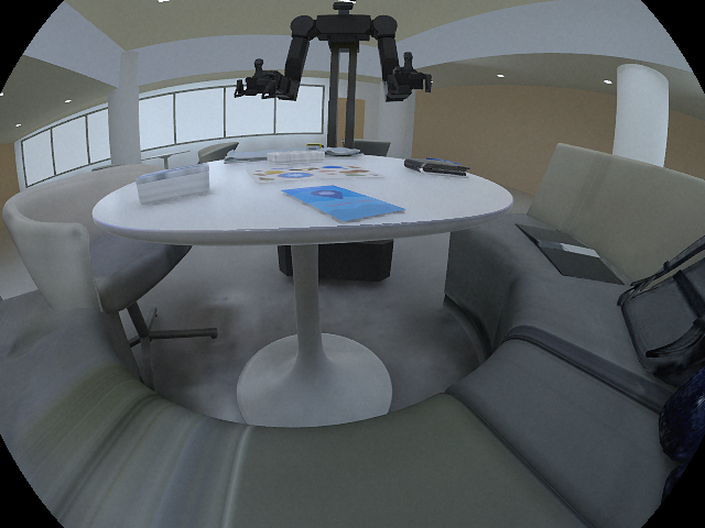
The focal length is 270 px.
Question: What's the camera depth reading for the white sticker sheet seen at <304, 177> in cm? Round it. Write numbers in words.
Answer: thirty-five centimetres

Question: Distance of the small white box seen at <176, 184> from camera < 56 centimetres?
Answer: yes

Question: Distance from camera: which is greater, the bright blue sachet seen at <329, 195> or the black folder seen at <586, 259>?
Answer: the black folder

